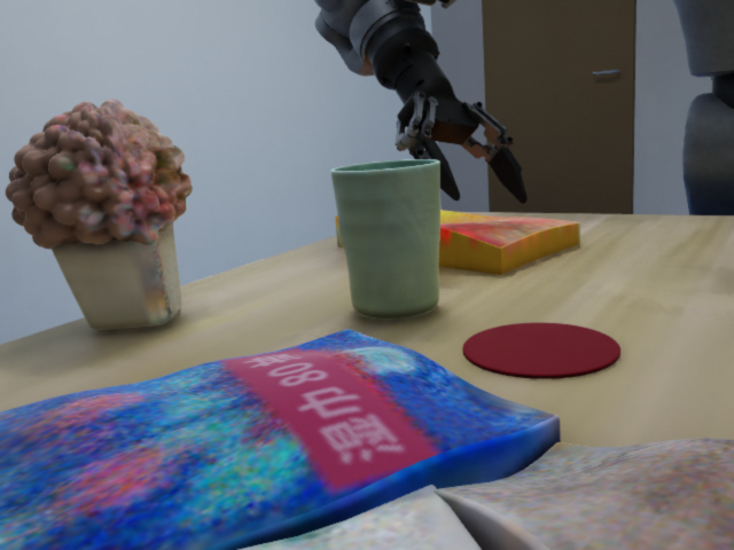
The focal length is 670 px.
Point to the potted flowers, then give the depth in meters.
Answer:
(101, 178), 0.458 meters

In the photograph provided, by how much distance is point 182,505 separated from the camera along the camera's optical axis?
215mm

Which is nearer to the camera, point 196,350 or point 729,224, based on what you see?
point 196,350

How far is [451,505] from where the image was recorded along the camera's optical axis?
21.1cm

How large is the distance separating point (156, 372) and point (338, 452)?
0.214 metres

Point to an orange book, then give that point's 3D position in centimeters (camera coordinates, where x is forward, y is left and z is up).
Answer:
(498, 240), at (59.8, -11.8, 3.1)

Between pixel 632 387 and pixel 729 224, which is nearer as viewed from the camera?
pixel 632 387

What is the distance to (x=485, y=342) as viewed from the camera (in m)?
0.417

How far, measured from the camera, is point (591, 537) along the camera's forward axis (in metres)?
0.181

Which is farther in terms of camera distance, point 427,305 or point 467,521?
point 427,305

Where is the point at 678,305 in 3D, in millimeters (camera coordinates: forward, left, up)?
(466, -217, -21)

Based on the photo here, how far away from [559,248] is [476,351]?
289 mm

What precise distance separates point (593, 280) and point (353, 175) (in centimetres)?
22.7

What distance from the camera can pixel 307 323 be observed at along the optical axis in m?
0.492

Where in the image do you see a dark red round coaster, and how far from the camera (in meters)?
[489, 352], 0.399 meters

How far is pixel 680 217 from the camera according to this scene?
2.587 feet

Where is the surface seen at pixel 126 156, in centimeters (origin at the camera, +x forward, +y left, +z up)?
(46.6, 16.8, 8.3)

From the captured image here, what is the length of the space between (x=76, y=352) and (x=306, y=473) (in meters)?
0.302

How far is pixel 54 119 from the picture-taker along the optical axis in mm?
477

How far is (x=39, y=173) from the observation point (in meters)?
0.464

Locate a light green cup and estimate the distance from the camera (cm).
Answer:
(398,236), 46.2 cm
